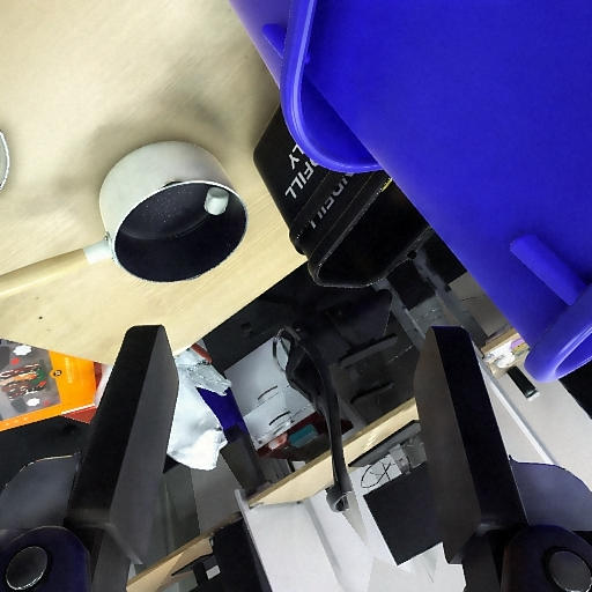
A string stretched from the white pot seen at (142, 241) to the white marshmallow seen at (215, 207) would measure eleven centimetres.
Straight-line distance, the point at (475, 192) to the point at (437, 508): ten centimetres.
When the white marshmallow seen at (215, 207) and the point at (315, 230) are compared by camera distance, the farther is the white marshmallow seen at (215, 207).
Comparing the white pot seen at (142, 241) and the point at (437, 508), the smaller distance from the camera belongs to the point at (437, 508).
The photo places the point at (475, 192) at a depth of fifteen centimetres.
The point at (315, 230) and the point at (487, 495) are forty-four centimetres apart.
distance from the point at (343, 149) to the point at (200, 176) is roughly thirty centimetres
By my estimate, the point at (487, 495) is seven centimetres from the camera.
